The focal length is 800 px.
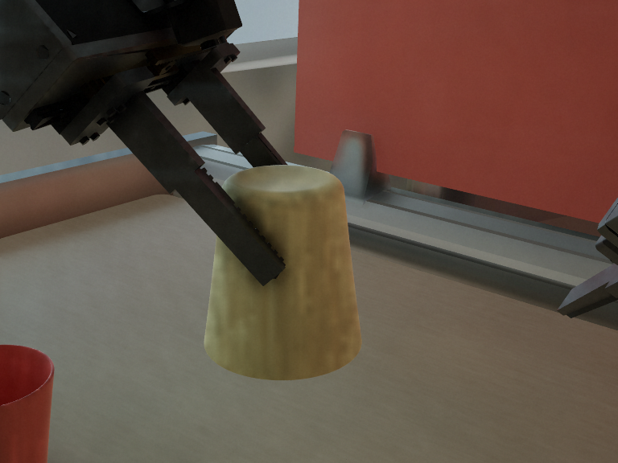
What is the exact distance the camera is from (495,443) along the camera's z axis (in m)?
0.559

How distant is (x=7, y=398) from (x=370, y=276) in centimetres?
41.9

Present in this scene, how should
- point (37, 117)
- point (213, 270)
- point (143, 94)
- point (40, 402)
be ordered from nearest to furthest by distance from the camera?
1. point (37, 117)
2. point (143, 94)
3. point (213, 270)
4. point (40, 402)

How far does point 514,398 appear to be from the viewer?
2.019 ft

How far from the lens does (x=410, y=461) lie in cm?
53.6

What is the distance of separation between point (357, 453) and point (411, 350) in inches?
6.27

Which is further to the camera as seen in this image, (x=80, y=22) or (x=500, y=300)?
(x=500, y=300)

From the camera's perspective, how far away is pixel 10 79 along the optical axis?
29.6cm

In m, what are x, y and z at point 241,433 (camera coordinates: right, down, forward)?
(-0.047, 0.142, 0.560)

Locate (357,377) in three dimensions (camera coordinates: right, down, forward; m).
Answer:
(0.039, 0.116, 0.638)

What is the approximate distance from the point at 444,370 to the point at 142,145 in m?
0.396

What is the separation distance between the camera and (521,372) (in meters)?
0.653

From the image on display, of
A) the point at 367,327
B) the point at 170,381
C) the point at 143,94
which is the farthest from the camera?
the point at 367,327

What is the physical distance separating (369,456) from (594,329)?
0.981 feet

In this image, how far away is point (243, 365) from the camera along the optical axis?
1.173 ft

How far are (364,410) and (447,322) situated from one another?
17.3cm

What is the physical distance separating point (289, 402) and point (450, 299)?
0.247 metres

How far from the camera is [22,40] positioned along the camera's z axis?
289 mm

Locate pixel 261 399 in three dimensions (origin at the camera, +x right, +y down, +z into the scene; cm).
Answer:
(-3.6, 12.7, 60.3)

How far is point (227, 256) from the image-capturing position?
355mm

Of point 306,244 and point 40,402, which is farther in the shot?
point 40,402

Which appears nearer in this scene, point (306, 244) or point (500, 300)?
point (306, 244)

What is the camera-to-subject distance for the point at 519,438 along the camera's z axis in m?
0.565
